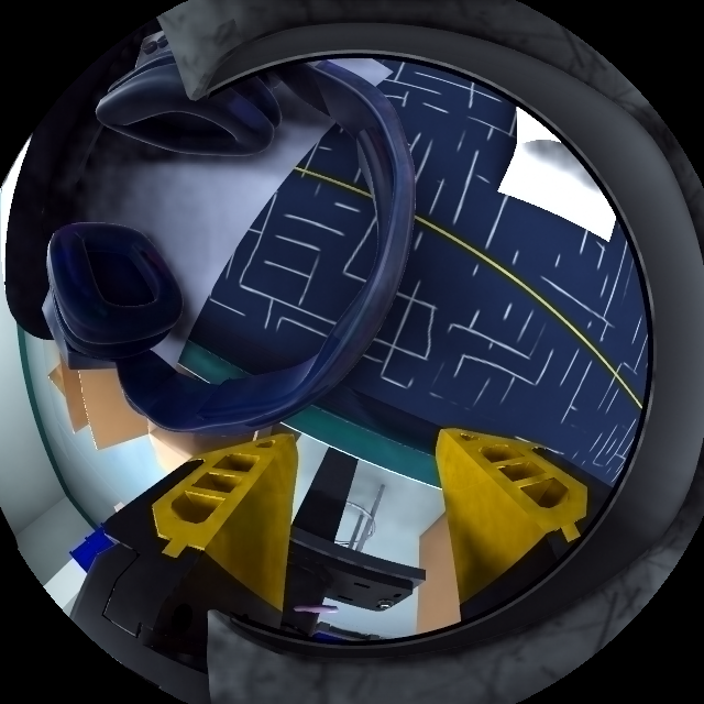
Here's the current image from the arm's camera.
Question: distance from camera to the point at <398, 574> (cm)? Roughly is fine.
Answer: 17 cm

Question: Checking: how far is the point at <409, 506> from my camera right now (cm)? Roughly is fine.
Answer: 106 cm

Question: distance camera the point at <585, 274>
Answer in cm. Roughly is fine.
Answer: 10 cm

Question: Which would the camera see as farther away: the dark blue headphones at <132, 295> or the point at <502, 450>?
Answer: the dark blue headphones at <132, 295>

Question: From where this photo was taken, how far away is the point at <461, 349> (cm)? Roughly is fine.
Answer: 13 cm

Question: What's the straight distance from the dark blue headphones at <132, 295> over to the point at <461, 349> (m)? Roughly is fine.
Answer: 0.18 m

